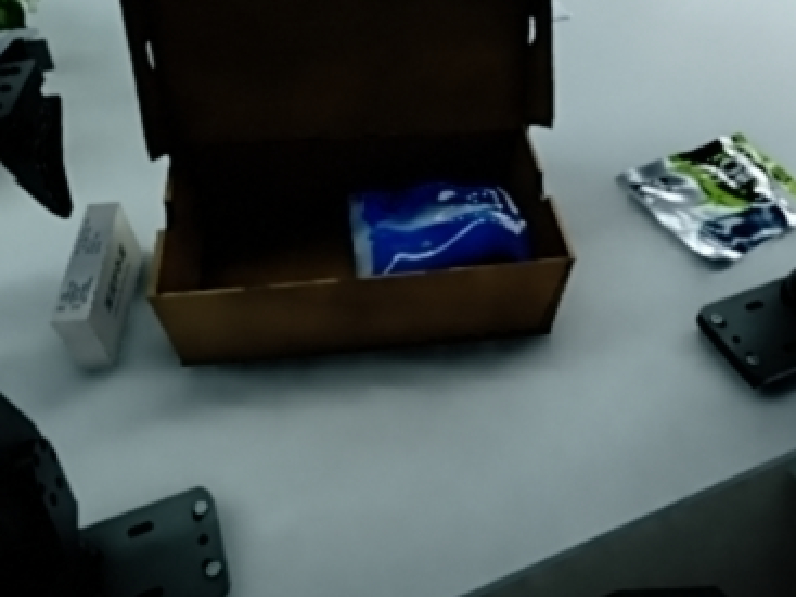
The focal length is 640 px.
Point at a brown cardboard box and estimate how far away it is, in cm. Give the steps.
Location: (276, 124)
Edge pixels: (147, 154), (552, 125)
Size in the image = sqrt((552 - 147)^2 + (154 - 125)^2) = 406 px
True size ≈ 32.4 cm
Distance from the camera = focal length * true size / size in the image = 640 * 32.4 / 406 = 51.1 cm
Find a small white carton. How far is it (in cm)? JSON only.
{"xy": [85, 298], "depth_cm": 46.0}
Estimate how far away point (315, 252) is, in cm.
56.4
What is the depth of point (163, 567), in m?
0.38
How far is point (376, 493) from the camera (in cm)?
42.9
